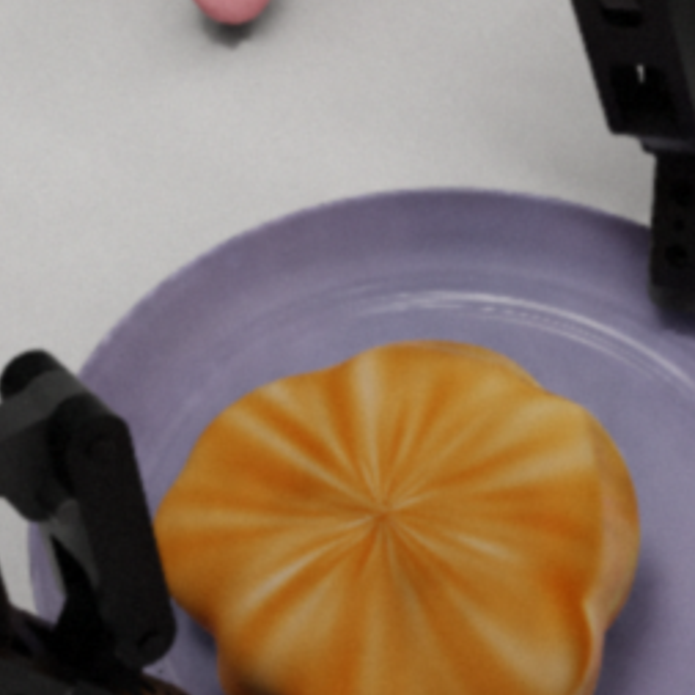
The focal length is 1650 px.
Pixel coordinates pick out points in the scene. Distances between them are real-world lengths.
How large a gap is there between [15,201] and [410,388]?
0.687ft

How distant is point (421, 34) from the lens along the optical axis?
577 mm

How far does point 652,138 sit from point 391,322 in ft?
0.293

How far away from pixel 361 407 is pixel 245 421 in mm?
27

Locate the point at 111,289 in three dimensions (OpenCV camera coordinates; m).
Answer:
(-0.072, -0.018, 0.504)

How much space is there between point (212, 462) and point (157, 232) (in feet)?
0.534

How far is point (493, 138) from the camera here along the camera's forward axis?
0.543m

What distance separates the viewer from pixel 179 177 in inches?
21.04

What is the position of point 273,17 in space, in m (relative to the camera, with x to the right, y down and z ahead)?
(-0.026, -0.116, 0.583)

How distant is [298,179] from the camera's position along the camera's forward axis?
533 millimetres

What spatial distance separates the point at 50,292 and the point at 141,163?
6.0 cm

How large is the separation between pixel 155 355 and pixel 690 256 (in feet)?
0.446

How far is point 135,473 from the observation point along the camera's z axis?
0.914 feet

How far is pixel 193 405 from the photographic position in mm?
421

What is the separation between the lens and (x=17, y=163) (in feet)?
1.770

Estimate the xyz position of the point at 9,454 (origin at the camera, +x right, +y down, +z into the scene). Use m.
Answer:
(-0.055, 0.018, 0.270)

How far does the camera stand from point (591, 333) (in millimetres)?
435

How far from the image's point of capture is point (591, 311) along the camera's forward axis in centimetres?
43.6
